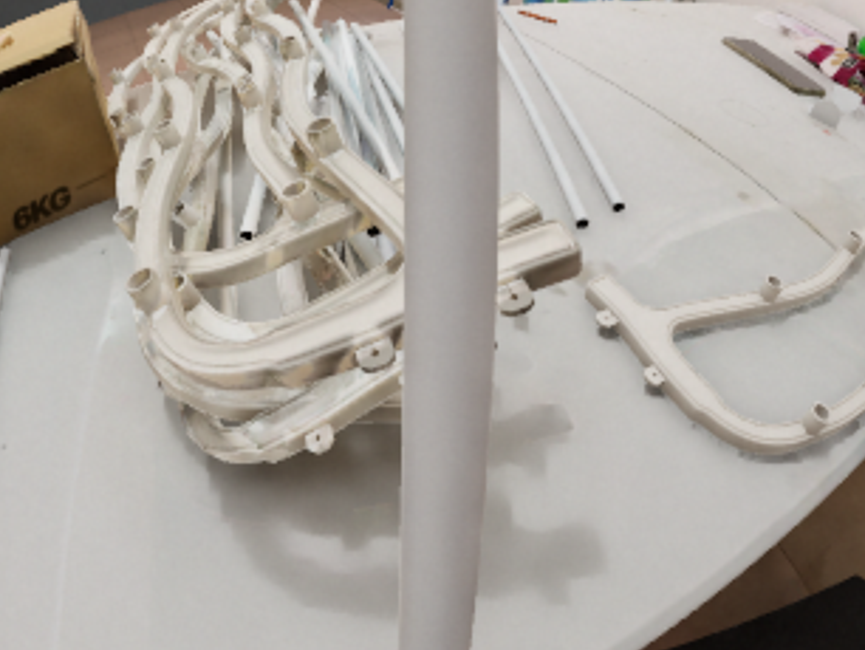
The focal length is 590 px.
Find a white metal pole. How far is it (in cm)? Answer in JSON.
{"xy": [465, 18], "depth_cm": 5.4}
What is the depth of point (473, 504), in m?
0.070
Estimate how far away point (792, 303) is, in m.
0.349
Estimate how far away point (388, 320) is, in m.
0.190
